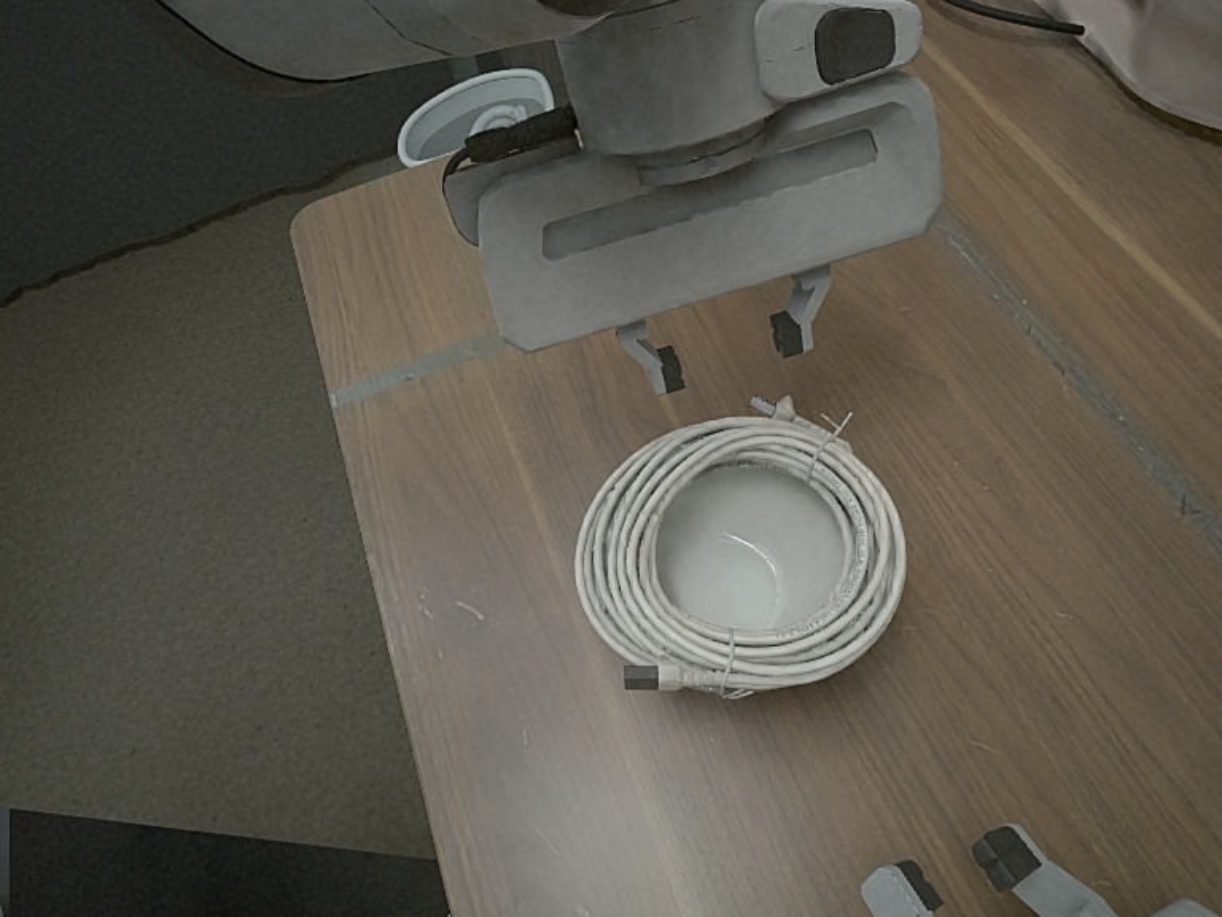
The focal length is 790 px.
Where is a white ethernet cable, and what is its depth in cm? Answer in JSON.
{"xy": [801, 645], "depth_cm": 35.1}
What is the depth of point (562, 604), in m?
0.472
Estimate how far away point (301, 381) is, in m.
1.701
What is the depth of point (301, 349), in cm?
174.5
